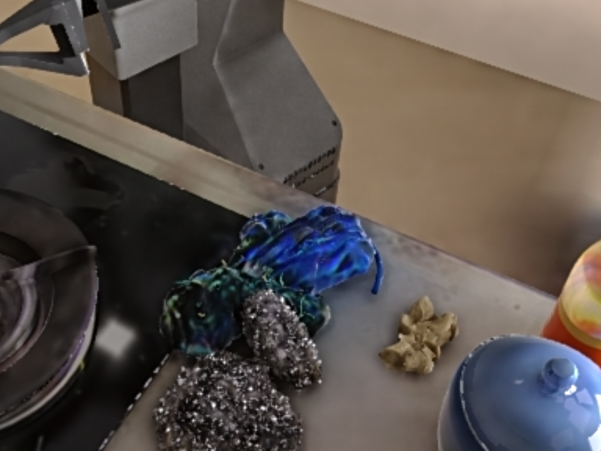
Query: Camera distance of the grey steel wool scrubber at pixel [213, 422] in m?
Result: 0.62 metres.
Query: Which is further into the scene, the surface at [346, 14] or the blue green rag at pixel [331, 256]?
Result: The surface at [346, 14].
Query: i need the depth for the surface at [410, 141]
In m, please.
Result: 2.00 metres.
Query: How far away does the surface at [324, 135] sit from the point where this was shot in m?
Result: 1.46 metres.
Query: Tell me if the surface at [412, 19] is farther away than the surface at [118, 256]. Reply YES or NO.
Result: YES.
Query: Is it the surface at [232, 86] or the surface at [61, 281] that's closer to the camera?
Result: The surface at [61, 281].
